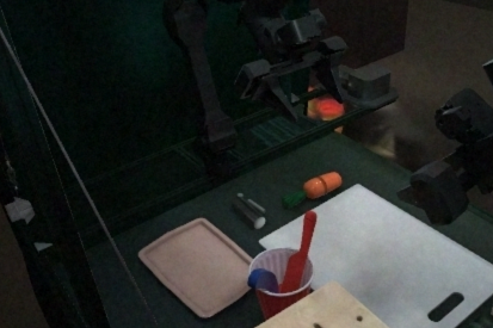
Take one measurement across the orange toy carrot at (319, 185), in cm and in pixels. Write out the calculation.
Actual span: about 14.5 cm
Edge pixels: (281, 201), (341, 177)
Span in pixels = sqrt((341 - 281)^2 + (201 - 177)^2) = 65 px
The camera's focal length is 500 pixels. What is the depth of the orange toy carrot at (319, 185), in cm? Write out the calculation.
Depth = focal length * actual span / span in pixels = 500 * 14.5 / 65 = 111.5 cm
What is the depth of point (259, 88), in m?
0.72
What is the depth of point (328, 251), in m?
0.93
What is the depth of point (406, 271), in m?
0.88
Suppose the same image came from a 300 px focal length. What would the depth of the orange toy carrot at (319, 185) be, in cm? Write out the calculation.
Depth = focal length * actual span / span in pixels = 300 * 14.5 / 65 = 66.9 cm
